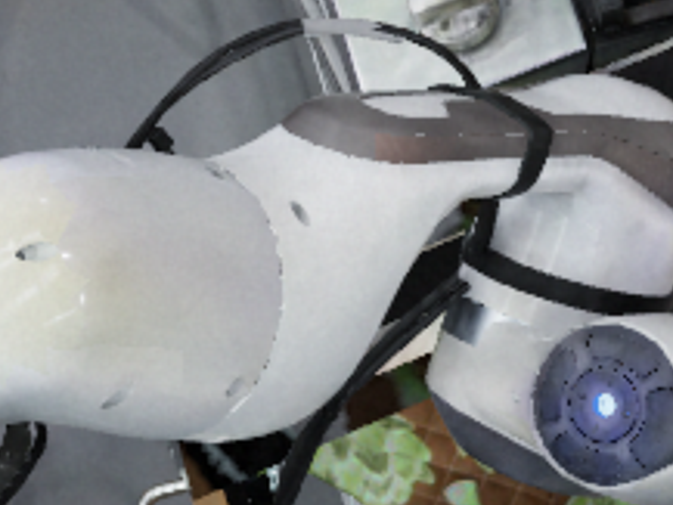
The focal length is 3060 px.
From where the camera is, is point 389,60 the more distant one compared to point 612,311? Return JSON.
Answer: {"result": true}
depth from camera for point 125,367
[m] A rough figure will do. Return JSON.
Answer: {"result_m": 1.1}
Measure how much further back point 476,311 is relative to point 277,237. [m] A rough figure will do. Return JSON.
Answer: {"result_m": 0.2}
